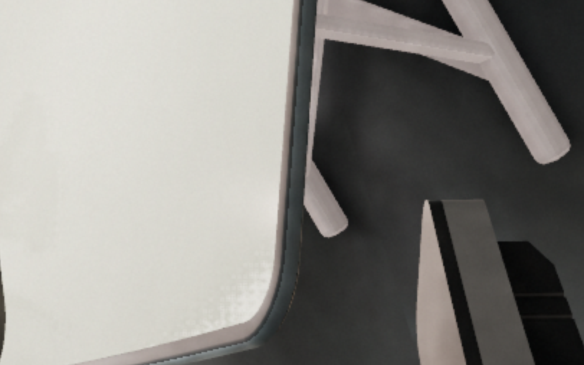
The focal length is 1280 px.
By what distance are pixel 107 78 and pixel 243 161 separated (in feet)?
0.372

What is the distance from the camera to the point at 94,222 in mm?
359

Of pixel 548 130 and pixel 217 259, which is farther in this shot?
pixel 548 130

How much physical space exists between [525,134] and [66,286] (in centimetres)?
15.3

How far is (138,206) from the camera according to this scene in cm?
32.7

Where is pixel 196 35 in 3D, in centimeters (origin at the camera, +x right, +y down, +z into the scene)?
(-2.4, -3.6, 31.3)

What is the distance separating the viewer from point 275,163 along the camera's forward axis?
10.15 inches

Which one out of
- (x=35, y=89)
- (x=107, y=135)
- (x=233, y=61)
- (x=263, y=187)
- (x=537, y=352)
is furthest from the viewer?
(x=35, y=89)

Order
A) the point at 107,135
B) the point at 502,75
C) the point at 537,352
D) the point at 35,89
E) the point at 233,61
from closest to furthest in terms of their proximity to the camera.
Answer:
the point at 537,352
the point at 233,61
the point at 107,135
the point at 502,75
the point at 35,89

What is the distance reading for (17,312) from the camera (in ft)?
1.356

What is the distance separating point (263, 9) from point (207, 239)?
52mm

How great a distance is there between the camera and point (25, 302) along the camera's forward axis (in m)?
0.408

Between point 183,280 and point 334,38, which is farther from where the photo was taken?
point 334,38

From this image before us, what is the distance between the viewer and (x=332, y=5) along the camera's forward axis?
0.462 m

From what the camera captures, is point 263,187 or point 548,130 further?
point 548,130

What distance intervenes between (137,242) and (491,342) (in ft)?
0.673

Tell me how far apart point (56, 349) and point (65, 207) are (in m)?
0.045

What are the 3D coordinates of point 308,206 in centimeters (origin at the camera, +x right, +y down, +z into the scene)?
(0.7, 1.0, 53.1)

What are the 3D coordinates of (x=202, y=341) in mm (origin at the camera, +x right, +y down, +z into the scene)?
(-19, 34, 273)

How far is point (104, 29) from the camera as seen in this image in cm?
38.6

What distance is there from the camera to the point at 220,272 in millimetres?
272

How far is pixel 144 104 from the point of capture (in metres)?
0.338

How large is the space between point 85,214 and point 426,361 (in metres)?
0.227
